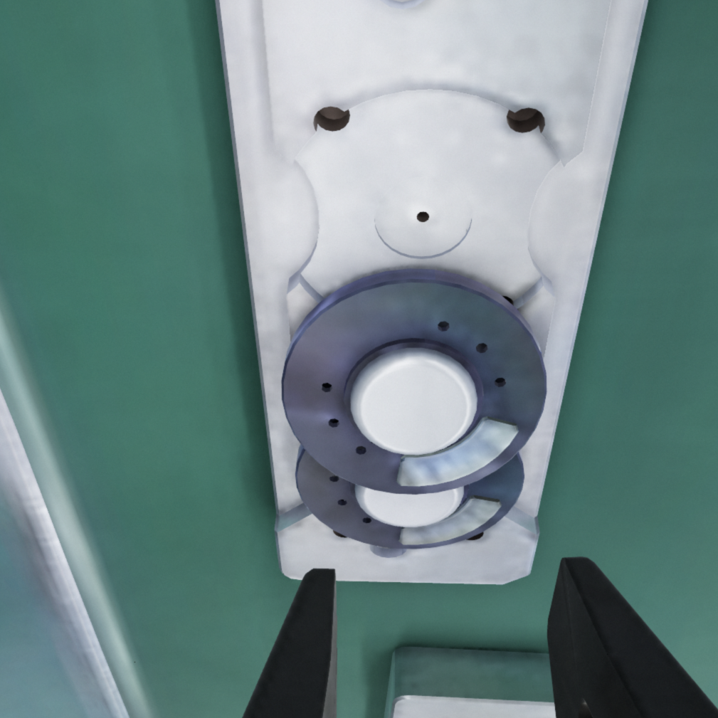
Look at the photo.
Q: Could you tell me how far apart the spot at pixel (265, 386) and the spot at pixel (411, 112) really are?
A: ~52 millimeters
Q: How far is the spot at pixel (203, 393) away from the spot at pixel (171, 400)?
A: ~6 millimeters
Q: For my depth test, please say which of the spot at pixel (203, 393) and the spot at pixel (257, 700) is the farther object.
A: the spot at pixel (203, 393)
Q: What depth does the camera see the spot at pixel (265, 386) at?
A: ~135 millimeters
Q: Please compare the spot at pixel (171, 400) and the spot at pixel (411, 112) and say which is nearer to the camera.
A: the spot at pixel (411, 112)
